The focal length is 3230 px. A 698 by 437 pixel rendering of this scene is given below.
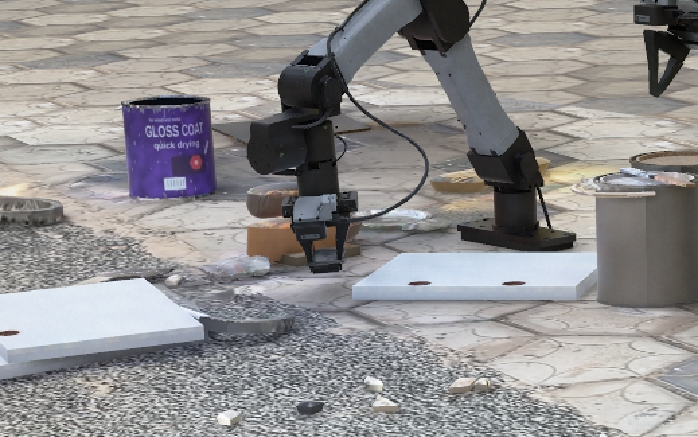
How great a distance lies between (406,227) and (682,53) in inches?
34.91

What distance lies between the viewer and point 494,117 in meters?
4.608

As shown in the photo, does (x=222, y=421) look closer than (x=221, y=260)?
Yes

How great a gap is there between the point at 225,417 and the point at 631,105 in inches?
103.44

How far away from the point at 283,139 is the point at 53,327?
0.438 m

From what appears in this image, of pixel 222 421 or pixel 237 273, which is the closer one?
pixel 222 421

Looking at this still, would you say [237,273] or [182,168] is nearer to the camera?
[237,273]

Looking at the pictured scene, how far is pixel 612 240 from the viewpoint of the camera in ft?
13.753

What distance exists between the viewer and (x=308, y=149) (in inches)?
172.08

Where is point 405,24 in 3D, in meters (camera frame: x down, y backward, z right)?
(-0.272, -4.531, 0.079)

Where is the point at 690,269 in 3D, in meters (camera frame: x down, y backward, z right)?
(0.066, -4.196, 0.444)

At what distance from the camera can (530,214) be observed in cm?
467.7

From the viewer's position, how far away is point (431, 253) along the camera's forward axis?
4567 mm

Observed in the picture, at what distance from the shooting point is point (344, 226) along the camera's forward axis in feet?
14.391

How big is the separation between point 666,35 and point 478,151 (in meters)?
0.678

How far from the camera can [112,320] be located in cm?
412.7

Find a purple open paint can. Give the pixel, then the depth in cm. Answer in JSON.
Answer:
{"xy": [164, 136], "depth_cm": 513.4}

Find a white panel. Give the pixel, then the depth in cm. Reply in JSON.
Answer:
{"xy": [433, 270], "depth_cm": 442.7}

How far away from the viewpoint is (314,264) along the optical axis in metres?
4.390
